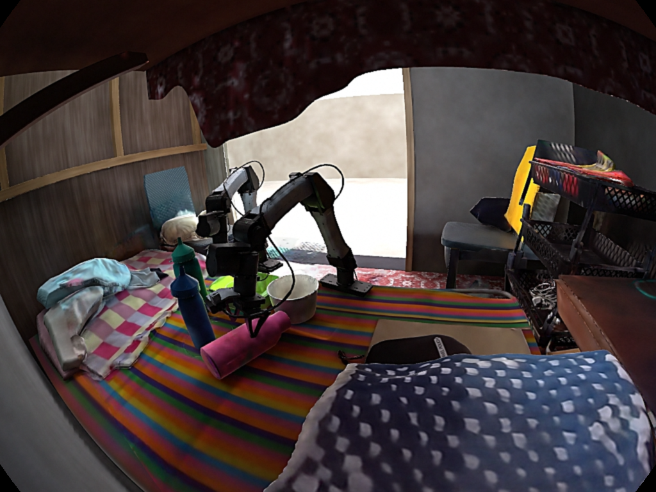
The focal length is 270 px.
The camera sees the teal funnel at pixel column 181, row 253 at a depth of 79.1 centimeters.
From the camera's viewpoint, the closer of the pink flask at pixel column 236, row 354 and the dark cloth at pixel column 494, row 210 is the pink flask.
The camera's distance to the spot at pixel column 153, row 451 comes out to 38.3 centimeters.
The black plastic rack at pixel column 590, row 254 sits 66.2 centimeters from the camera.
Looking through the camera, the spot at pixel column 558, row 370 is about 24.0 centimeters away.
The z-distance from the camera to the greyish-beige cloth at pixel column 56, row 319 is 57.8 centimeters.
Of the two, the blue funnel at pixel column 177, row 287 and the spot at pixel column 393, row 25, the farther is the blue funnel at pixel column 177, row 287.
